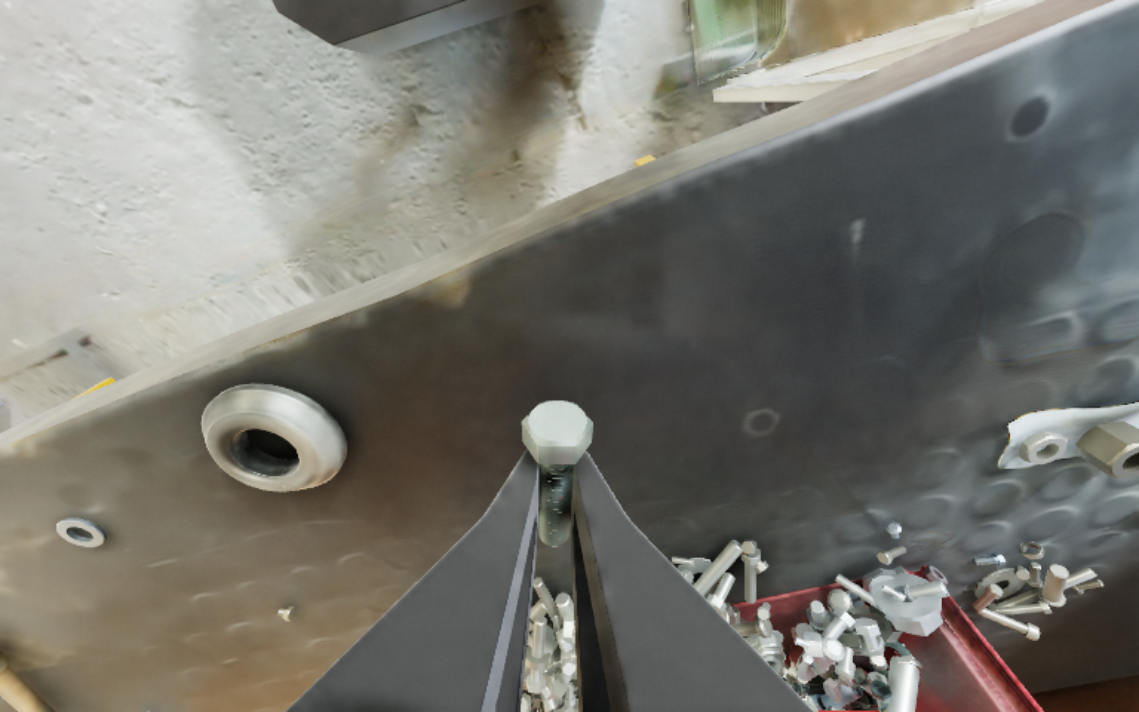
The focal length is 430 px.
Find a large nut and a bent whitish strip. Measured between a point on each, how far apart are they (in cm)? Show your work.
Large nut: at (1121, 439), depth ≈ 16.1 cm
Bent whitish strip: at (1075, 417), depth ≈ 16.8 cm
Offset in the image plane ≈ 1.2 cm
Depth offset = 16.8 − 16.1 = 0.7 cm
Distance = √(offset in the image plane² + depth offset²) = √(1.2² + 0.7²) = 1.4 cm
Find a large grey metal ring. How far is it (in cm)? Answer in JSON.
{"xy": [281, 416], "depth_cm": 14.9}
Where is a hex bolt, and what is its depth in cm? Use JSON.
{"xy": [564, 429], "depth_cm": 9.2}
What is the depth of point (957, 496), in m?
0.19
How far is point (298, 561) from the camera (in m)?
0.20
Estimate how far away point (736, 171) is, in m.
0.12
